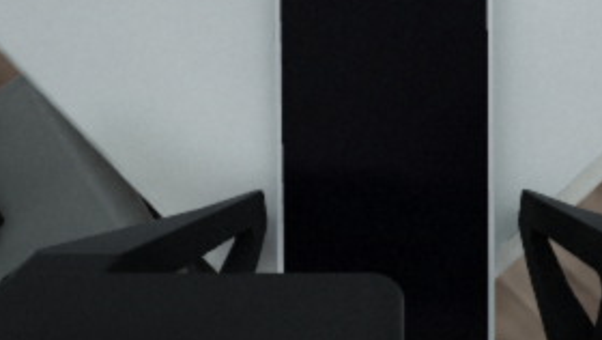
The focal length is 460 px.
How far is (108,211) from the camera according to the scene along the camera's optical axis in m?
0.81

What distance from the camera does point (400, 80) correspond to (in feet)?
0.51

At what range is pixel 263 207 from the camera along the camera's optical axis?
16.6cm

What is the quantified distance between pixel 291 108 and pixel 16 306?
0.10 meters

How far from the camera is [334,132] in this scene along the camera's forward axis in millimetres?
163

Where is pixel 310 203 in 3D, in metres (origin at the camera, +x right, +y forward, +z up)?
(0.007, 0.168, -0.011)

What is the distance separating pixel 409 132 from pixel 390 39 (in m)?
0.03

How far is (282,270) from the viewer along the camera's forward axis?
0.568 ft

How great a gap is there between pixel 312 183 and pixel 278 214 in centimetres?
1.6

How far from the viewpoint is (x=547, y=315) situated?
0.407 feet

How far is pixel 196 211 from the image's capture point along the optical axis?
131mm

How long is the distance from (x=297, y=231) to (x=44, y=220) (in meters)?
0.76

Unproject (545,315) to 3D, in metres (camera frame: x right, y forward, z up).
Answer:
(0.073, 0.126, -0.043)

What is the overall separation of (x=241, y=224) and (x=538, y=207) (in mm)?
89

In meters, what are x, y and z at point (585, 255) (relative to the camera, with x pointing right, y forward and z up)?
(0.067, 0.096, -0.020)

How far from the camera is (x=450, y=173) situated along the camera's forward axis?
0.510ft

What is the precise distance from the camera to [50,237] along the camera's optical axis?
0.83m

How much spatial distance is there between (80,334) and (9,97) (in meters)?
0.85
